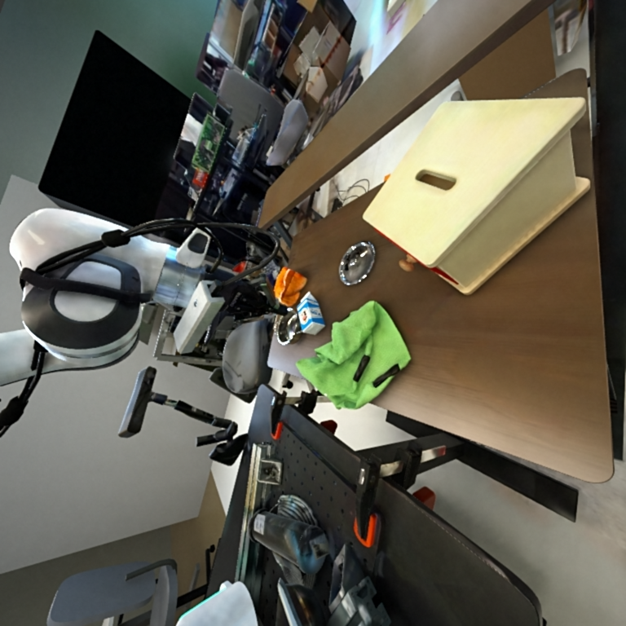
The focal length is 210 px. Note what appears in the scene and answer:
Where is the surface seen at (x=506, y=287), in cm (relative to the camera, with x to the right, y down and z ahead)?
(22.9, -3.0, 25.3)

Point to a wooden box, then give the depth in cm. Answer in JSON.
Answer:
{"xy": [497, 178], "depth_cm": 18.8}

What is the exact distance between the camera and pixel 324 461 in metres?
0.385

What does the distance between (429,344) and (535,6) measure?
33.8 centimetres

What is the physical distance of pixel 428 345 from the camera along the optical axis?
0.305 meters

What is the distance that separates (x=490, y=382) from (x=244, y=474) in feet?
2.114

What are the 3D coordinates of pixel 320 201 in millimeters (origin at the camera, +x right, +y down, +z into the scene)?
(75, -1082, 2076)

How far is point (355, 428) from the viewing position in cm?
119.0

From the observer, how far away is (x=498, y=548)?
26.78 inches

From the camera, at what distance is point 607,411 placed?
0.590 feet

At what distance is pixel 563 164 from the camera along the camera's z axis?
0.193m

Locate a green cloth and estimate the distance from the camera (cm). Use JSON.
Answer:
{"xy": [357, 339], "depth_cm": 38.4}

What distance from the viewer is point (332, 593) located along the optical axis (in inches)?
11.00

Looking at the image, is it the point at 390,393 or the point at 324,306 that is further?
the point at 324,306

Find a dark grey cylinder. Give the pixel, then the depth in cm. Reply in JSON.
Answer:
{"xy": [293, 552], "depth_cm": 31.9}

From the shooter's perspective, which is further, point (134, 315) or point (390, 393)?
point (390, 393)

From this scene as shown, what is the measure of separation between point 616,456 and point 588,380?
2.320 ft

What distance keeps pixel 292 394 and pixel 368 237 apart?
1.537 meters

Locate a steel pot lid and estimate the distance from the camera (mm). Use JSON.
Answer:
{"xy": [358, 255], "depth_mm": 457}

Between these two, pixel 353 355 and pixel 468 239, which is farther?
pixel 353 355

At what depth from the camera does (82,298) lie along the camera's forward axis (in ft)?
0.730
